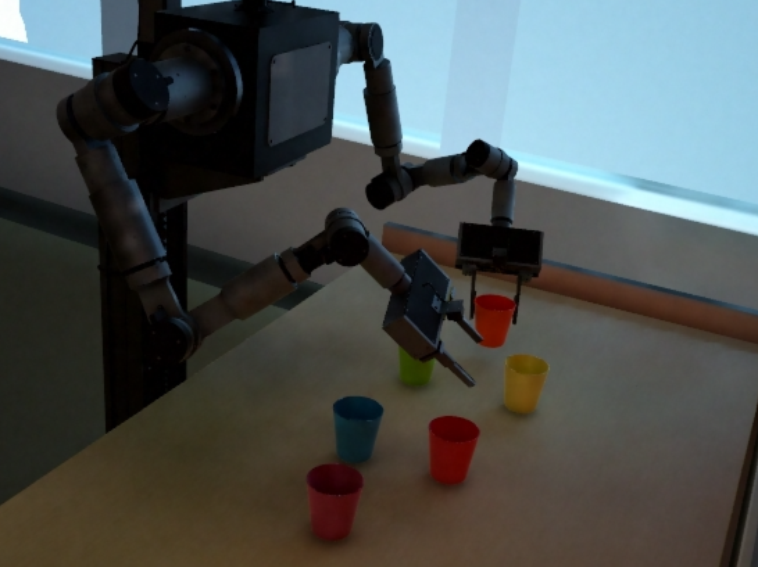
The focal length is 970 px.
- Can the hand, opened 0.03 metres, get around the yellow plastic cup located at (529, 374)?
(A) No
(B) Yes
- (A) No
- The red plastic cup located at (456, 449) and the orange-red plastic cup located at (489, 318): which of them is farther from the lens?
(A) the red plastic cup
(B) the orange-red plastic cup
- (B) the orange-red plastic cup
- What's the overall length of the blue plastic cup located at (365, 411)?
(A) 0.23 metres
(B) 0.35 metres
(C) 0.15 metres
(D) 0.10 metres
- (D) 0.10 metres
